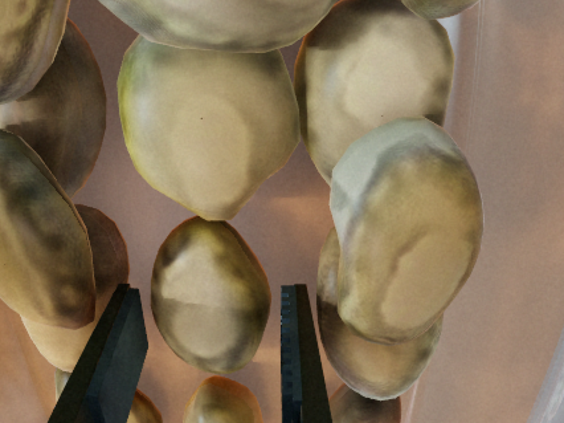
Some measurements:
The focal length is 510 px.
Could you estimate how far the shellfish seen at <201, 260> is from the camera? Tell me briefly.
That's 135 millimeters.

Tell me if point <172, 13> is nearer to the camera than 200 millimeters. Write 1 for yes and 0 for no.
1

Straight-line distance, the shellfish seen at <201, 260> to point <354, 212>? Tell me briefly.
Best guess: 47 millimeters.

Could you estimate how far point <197, 97> is from the camera? Tell me briefly.
Its depth is about 111 millimeters.

